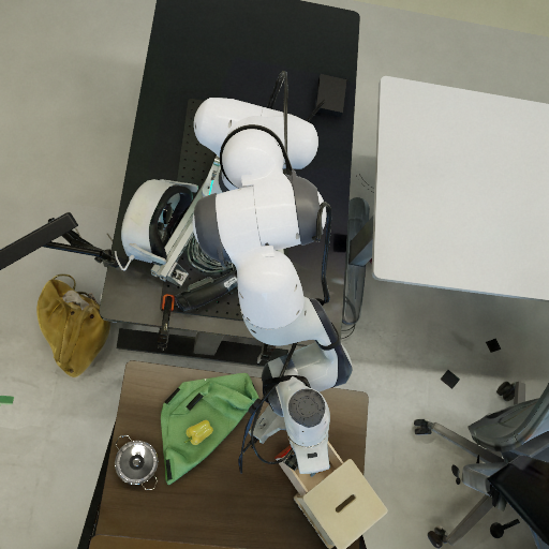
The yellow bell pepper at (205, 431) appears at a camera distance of 1.58 meters.
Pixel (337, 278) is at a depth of 1.72 meters.
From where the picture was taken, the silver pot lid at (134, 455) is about 1.55 meters away.
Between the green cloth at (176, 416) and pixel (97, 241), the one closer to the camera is the green cloth at (176, 416).
